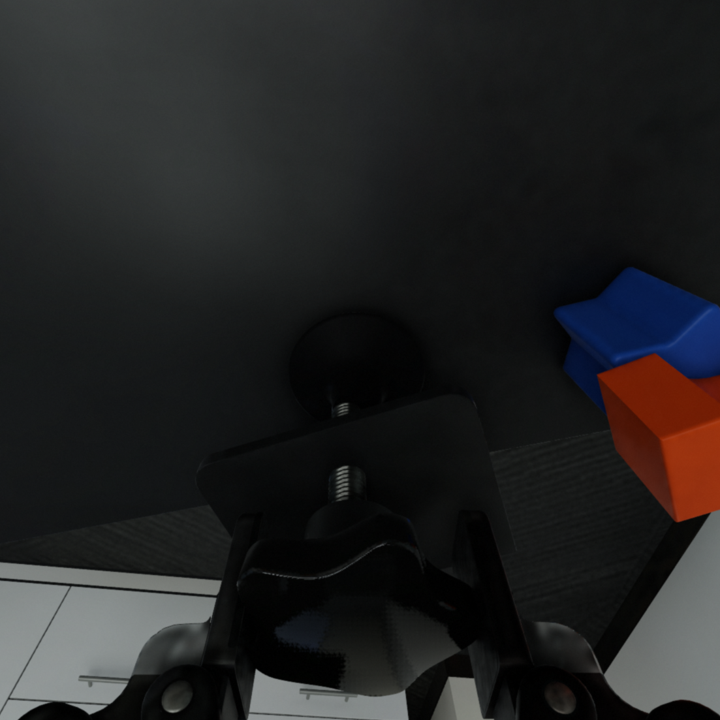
<question>I'm wondering how far the surface at x=630, y=378 is from the surface at x=696, y=115. Give it in cm.</question>
<answer>7.9</answer>
<question>Of the two, the surface at x=455, y=438 and the blue block at pixel x=616, y=317, which is closest to the camera?</question>
<answer>surface at x=455, y=438</answer>
<question>Estimate the real-world distance between the surface at x=290, y=644 and the blue block at pixel x=616, y=317. Give it in cm.</question>
<answer>12.4</answer>
<question>Find the depth of the surface at x=696, y=115. Give it in cm.</question>
<answer>14.1</answer>
